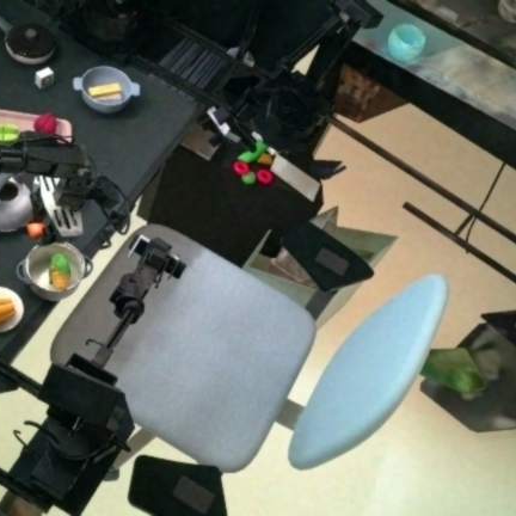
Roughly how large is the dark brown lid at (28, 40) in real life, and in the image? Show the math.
True size ~ 11.4 cm
Opposite edges: (5, 40), (54, 40)
Size in pixels = 54 - 5 = 49 px
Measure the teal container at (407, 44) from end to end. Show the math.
True size ~ 10.7 cm
Opposite edges: (397, 58), (414, 25)
Size in pixels = sqrt((414 - 397)**2 + (58 - 25)**2) = 37 px
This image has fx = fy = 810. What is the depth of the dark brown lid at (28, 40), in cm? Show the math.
Depth = focal length * true size / size in pixels = 810 * 11.4 / 49 = 188.4 cm
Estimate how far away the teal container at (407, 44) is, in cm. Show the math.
Depth = focal length * true size / size in pixels = 810 * 10.7 / 37 = 234.2 cm
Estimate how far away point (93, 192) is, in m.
1.472
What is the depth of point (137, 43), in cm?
201.9
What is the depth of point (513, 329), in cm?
269.9
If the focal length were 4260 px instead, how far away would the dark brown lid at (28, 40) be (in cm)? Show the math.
Depth = focal length * true size / size in pixels = 4260 * 11.4 / 49 = 991.1 cm
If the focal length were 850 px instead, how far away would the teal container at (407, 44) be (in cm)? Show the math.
Depth = focal length * true size / size in pixels = 850 * 10.7 / 37 = 245.8 cm
